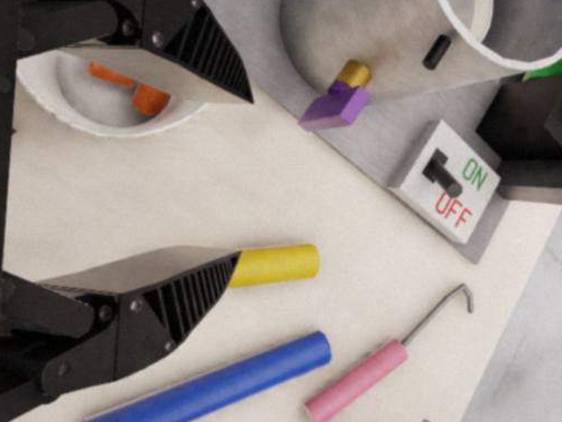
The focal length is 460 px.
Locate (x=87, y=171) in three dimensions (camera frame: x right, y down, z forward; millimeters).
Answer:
(-99, -23, 285)

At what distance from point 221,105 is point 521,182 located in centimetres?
23.2

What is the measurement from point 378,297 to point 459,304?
0.08 metres

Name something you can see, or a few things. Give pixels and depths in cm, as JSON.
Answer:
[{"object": "yellow pipe", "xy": [264, 264], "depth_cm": 29.7}, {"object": "blue pipe", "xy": [257, 371], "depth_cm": 30.4}, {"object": "hook", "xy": [316, 404], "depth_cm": 32.7}]

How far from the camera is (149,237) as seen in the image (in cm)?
29.8

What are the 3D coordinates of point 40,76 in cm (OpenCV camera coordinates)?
(-9.9, -5.9, 22.9)

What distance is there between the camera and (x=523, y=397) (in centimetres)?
125.2

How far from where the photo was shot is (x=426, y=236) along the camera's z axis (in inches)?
14.21

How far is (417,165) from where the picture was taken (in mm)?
324

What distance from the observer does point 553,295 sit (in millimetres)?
1262

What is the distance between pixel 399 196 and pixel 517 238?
5.69 inches

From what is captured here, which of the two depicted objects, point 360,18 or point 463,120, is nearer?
point 360,18

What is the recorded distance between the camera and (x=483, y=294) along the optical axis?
0.39 metres

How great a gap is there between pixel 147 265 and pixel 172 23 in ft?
0.24

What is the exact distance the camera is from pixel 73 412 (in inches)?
11.66

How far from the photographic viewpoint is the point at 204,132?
30.1 centimetres

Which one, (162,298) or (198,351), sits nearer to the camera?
(162,298)
